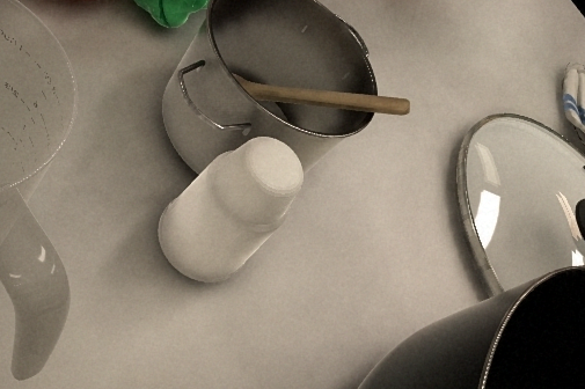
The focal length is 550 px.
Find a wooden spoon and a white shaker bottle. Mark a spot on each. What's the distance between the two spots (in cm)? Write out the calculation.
Wooden spoon: at (270, 92), depth ≈ 28.1 cm
White shaker bottle: at (205, 214), depth ≈ 22.3 cm
Offset in the image plane ≈ 6.4 cm
Depth offset = 28.1 − 22.3 = 5.8 cm
Distance = √(offset in the image plane² + depth offset²) = √(6.4² + 5.8²) = 8.6 cm
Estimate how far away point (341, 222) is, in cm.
32.0
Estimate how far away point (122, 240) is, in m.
0.243
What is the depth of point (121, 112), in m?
0.275
